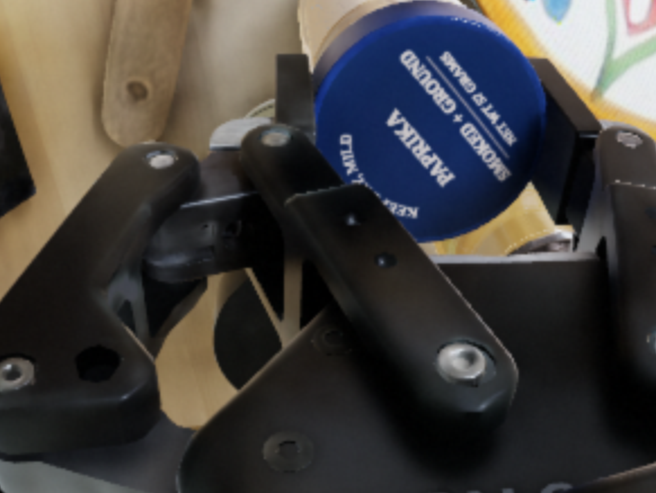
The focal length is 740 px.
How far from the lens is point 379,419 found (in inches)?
3.01

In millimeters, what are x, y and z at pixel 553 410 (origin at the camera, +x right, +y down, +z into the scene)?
(25, 18, 78)

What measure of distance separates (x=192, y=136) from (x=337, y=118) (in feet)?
0.436

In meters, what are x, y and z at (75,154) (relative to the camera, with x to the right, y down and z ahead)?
(-0.094, -0.034, 0.261)

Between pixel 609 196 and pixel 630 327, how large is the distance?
30 mm

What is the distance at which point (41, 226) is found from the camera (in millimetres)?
276

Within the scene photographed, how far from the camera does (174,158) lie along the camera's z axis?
0.371ft

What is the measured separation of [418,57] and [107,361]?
8.5cm

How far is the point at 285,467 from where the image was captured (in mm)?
71

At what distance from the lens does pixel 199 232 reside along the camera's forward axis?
11.7 cm

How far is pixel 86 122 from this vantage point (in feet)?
0.837

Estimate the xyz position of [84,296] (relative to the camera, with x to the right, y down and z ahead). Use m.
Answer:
(-0.029, 0.006, 0.086)

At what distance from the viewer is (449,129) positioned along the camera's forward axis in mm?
144

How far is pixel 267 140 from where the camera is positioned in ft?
0.385

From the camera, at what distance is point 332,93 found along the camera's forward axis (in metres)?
0.139
